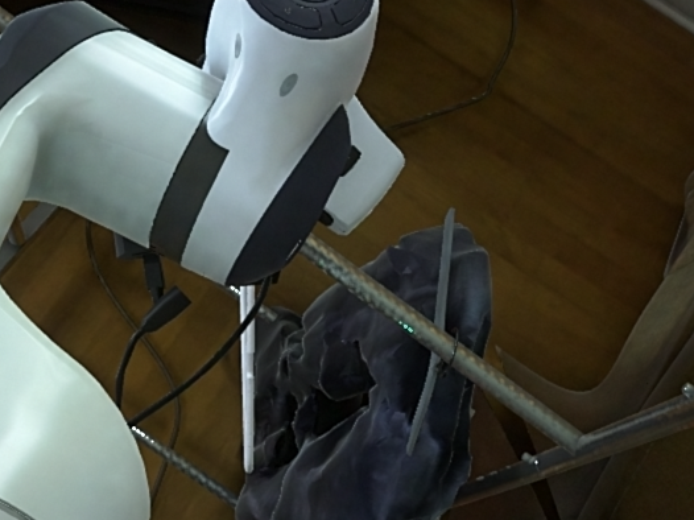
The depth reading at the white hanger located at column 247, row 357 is 111 centimetres.
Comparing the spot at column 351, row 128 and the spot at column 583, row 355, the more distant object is the spot at column 583, row 355.
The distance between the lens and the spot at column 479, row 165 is 198 centimetres.
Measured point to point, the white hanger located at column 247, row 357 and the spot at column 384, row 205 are 86 centimetres apart.
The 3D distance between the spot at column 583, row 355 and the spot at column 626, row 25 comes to 64 centimetres.
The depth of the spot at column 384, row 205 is 193 centimetres.
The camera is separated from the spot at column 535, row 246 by 195 centimetres.
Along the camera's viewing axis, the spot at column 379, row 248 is 191 centimetres out.
